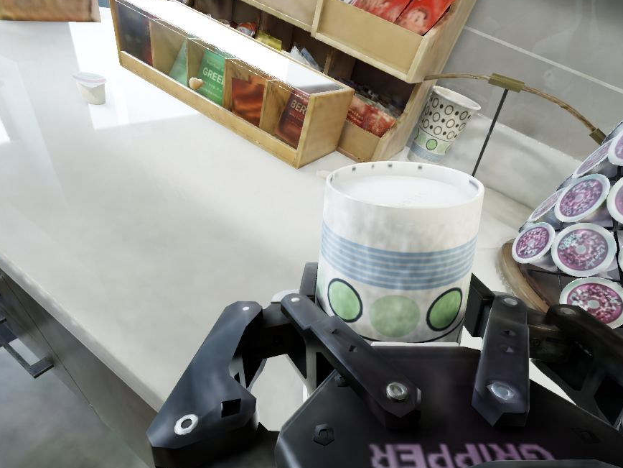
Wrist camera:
How long is the wooden tea box at <286, 90> in reality?
A) 129 mm
B) 185 mm
C) 376 mm
D) 263 mm

C)

Tell me the distance from the camera to the wooden tea box at <286, 90>.
A) 536 mm
B) 351 mm

B)

Measure the red packet at <436, 7> to the wooden tea box at <286, 90>, straight line.
A) 212 mm
B) 104 mm

A)

